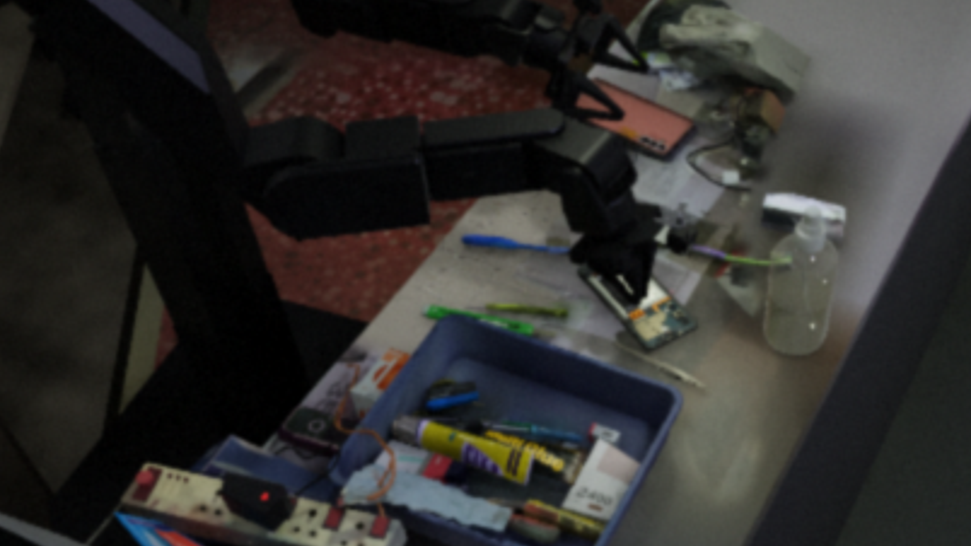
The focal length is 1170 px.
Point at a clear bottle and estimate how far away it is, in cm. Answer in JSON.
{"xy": [791, 274], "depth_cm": 123.9}
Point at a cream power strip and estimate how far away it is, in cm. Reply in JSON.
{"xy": [194, 496], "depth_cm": 116.3}
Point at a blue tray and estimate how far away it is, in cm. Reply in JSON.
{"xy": [571, 395], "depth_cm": 130.4}
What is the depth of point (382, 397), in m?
1.236
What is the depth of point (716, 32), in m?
1.548
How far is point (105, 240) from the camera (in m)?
2.629
